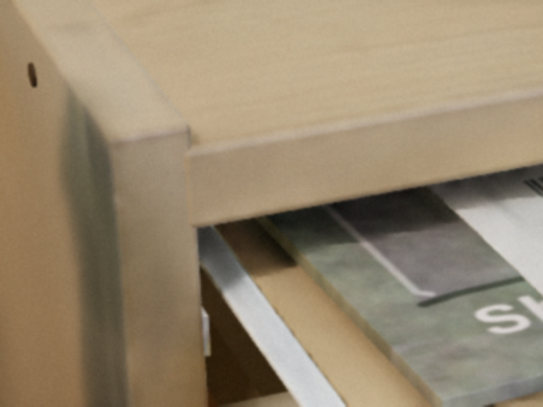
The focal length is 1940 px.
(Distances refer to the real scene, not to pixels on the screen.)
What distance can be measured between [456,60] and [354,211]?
1.60 inches

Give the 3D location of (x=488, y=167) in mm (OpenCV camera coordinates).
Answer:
(47, -8, 417)

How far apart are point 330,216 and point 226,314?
276 mm

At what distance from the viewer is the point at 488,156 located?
16.37 inches

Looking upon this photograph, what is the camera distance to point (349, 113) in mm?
404

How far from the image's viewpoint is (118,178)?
38.9cm

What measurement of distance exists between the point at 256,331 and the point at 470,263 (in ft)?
0.160

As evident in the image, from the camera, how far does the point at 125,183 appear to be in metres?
0.390

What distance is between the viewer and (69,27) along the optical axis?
1.452 ft

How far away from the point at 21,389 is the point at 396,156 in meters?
0.193

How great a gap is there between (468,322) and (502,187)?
0.056 meters

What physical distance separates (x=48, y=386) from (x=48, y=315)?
2.9 cm

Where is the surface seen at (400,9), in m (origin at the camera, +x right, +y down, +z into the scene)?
(0.031, -0.046, 0.459)

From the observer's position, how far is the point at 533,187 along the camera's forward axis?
433mm

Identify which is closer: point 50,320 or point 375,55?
point 375,55

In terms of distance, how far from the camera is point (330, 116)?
40.3 centimetres

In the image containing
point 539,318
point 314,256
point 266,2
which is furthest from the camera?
point 266,2

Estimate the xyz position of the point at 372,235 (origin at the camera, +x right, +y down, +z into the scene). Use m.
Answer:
(0.022, 0.007, 0.423)

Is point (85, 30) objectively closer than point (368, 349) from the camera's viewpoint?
No

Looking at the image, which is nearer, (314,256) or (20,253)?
(314,256)

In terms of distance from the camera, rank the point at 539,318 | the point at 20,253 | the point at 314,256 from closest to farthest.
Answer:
1. the point at 539,318
2. the point at 314,256
3. the point at 20,253

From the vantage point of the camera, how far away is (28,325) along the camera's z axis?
52.7cm

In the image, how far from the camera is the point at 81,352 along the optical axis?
1.500ft
